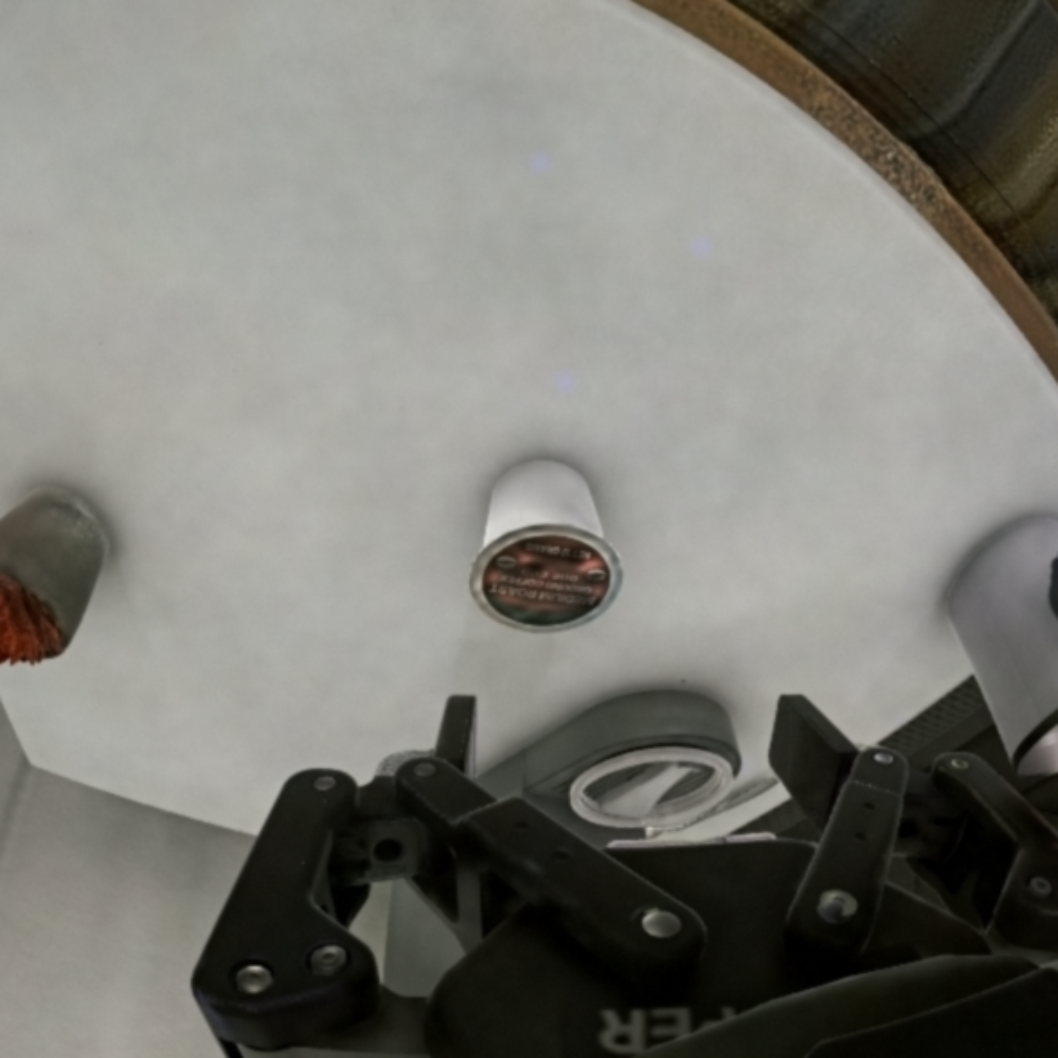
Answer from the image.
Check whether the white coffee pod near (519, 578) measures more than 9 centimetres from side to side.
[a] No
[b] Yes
[a] No
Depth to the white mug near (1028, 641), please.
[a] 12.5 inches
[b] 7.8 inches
[b] 7.8 inches
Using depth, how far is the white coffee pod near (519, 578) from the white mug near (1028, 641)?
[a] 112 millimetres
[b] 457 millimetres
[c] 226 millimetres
[c] 226 millimetres
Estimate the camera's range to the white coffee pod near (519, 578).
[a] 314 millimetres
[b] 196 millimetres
[b] 196 millimetres
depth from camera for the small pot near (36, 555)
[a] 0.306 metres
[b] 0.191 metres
[b] 0.191 metres
